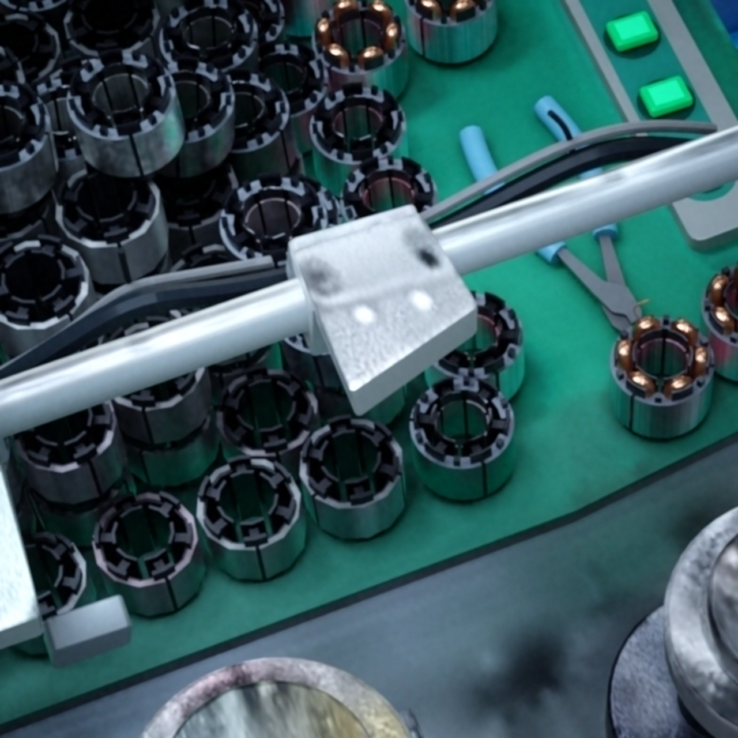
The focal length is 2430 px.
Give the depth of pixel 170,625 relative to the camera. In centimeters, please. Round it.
87 cm
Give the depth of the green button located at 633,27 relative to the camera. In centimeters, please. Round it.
98 cm
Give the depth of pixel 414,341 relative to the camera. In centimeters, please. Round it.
74 cm
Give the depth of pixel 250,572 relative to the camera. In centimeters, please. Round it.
87 cm
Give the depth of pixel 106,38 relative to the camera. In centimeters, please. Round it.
93 cm
